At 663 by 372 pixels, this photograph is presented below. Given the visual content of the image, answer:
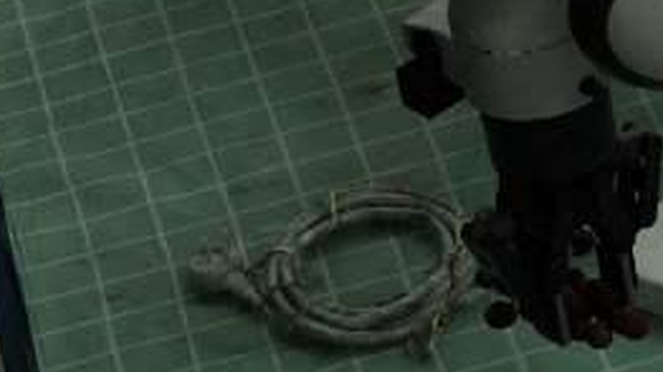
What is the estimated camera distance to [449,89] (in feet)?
7.673

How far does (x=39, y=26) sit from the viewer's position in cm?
298.2

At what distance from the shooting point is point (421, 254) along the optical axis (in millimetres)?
2655

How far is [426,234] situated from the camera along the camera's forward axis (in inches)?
105.22

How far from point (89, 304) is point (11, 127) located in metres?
0.241

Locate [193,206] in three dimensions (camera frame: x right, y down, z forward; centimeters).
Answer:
(-9.3, 1.4, 275.3)

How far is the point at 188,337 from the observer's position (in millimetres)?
2629

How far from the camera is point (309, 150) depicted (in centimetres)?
277.9

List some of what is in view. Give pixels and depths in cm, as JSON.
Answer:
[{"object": "gray coiled power cord", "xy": [294, 315], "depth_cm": 259.9}]

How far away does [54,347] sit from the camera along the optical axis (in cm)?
264.8

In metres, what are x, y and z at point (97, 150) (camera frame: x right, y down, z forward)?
(-0.163, -0.025, 2.832)

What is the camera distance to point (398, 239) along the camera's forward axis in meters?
2.674

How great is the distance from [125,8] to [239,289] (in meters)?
0.399
